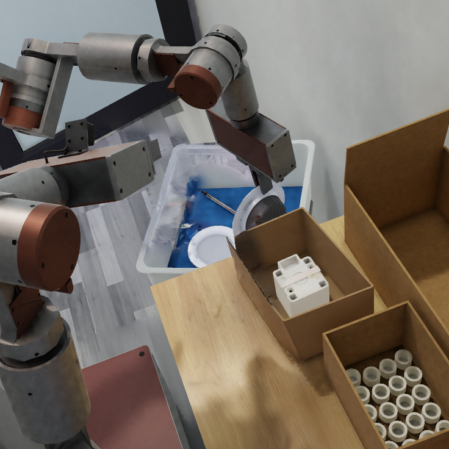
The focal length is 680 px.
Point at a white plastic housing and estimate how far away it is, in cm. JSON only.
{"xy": [296, 299], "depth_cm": 89.0}
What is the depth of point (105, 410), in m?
1.462
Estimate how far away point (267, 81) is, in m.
1.757
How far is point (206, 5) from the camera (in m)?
2.141
